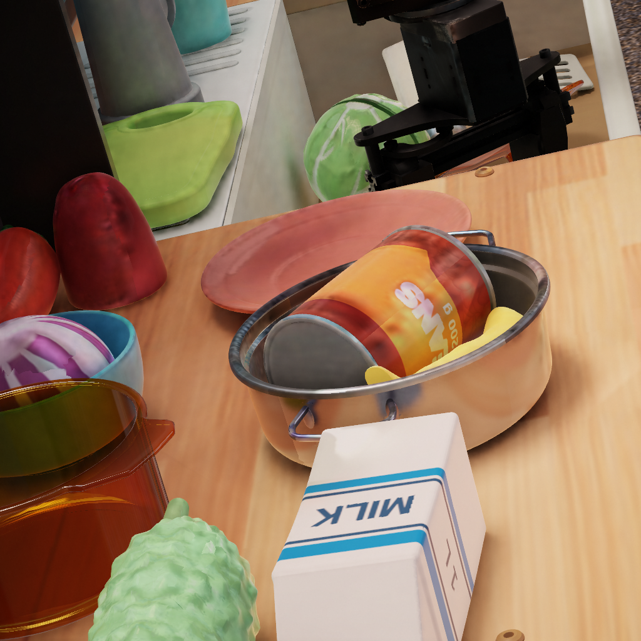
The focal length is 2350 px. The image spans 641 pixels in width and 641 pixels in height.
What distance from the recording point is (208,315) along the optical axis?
2.703ft

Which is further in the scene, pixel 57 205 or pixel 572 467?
pixel 57 205

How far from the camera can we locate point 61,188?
89.0 cm

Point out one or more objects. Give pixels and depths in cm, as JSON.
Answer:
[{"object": "dark red toy", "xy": [109, 216], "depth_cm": 84.4}]

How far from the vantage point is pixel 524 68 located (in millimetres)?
1004

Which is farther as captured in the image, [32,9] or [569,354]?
[32,9]

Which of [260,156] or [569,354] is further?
[260,156]

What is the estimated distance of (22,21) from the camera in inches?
34.09

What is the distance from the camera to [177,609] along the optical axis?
0.560m

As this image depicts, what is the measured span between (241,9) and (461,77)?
25.6 cm

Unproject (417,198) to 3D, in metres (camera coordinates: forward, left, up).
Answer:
(0.846, -0.035, 0.044)

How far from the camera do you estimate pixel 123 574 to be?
1.890 ft

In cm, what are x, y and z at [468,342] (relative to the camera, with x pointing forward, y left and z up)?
(68.6, -4.3, -0.6)

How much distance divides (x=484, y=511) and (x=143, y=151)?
37.6 cm

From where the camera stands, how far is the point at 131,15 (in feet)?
3.354

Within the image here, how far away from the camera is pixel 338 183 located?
1.084 m

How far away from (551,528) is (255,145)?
0.415m

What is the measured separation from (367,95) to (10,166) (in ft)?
0.845
